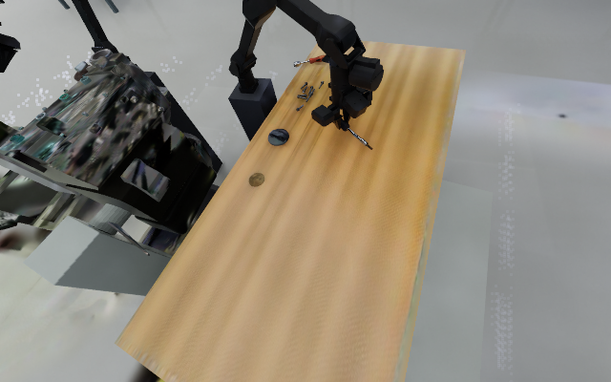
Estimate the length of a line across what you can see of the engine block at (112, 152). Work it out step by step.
Actual size ≈ 46.0 cm
Edges: (90, 198), (149, 79)
Size in pixels = √((149 − 90)² + (198 − 79)²) = 133 px
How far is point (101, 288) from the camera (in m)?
0.812
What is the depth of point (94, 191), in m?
0.723
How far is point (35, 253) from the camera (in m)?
0.742
